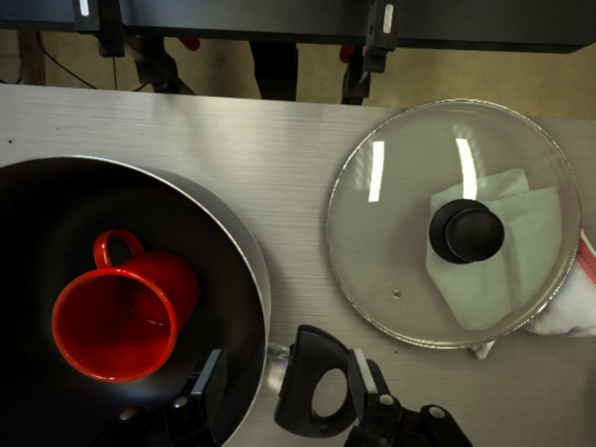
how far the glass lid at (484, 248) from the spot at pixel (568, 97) 1485 mm
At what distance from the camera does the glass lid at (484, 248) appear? 232 mm
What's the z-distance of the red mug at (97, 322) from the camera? 248 mm
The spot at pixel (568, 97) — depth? 1196 mm
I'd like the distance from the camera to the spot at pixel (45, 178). 219 mm
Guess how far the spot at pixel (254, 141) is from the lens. 280 mm
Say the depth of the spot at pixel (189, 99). 272 mm
